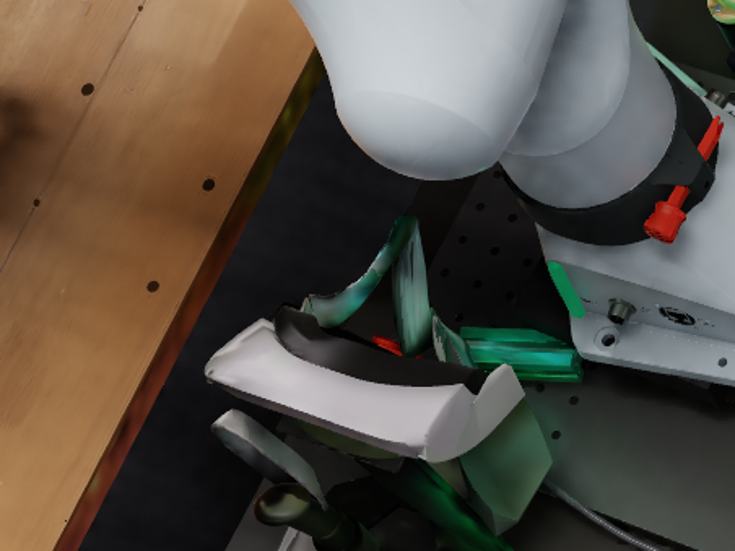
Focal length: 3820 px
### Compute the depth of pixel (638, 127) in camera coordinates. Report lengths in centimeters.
221

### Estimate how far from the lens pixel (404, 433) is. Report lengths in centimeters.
221

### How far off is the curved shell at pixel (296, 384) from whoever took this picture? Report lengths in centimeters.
224

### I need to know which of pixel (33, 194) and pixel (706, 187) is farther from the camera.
pixel (33, 194)

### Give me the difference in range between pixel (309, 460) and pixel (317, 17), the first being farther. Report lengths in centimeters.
42

